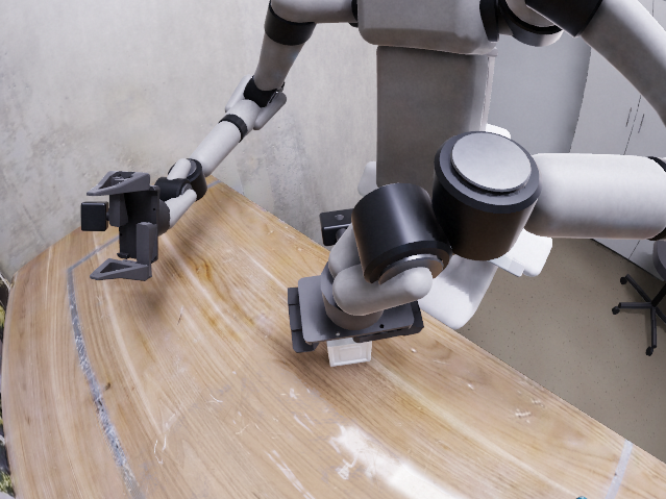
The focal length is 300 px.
Point <412, 345> to point <417, 275>, how far? I need it in cm. Answer: Close to 25.3 cm.
How far does point <187, 202> lie from the point of view of this shot? I need it in cm. Answer: Depth: 41.4 cm.
From where this photo was taken, how far away is point <429, 10>? I need it in cm. Answer: About 27.6 cm from the camera.
is the camera less than 33 cm away from point <565, 3>
Return a boolean. Answer: True
depth check: point <417, 275> beyond point <412, 345>? Return a boolean. Answer: False
More than 220 cm between the camera and point <549, 348>? Return a boolean. Answer: False
What distance is point <427, 139> from the camera at? I need it in cm. Answer: 42.5 cm.
